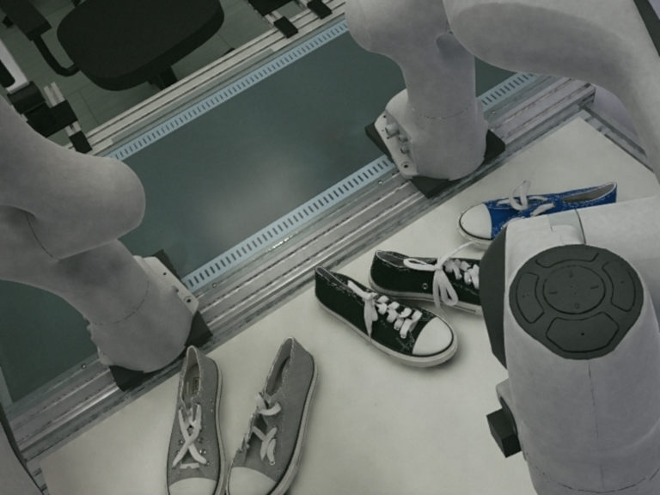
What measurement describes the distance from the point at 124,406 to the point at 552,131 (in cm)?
89.2

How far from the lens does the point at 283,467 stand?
38.41 inches

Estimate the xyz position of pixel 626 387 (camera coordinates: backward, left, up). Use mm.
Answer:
(-361, -155, -73)

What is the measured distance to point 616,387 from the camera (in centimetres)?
35.9

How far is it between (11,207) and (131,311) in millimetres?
245

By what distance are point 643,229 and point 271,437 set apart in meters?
0.679

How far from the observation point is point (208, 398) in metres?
1.042

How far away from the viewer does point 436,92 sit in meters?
1.062

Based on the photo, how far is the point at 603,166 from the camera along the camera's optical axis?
1.188 meters

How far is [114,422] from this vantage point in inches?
43.37

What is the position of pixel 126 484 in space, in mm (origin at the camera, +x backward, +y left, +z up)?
(-1041, 306, -357)

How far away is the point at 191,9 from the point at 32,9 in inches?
18.15

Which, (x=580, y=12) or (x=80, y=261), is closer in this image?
(x=580, y=12)

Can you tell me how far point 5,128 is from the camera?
0.733m

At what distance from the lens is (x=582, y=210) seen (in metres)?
0.467

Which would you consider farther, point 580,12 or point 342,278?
point 342,278

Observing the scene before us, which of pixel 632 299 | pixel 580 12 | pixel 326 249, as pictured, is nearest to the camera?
pixel 632 299

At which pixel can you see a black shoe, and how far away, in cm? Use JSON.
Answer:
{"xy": [377, 320], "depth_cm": 105.8}
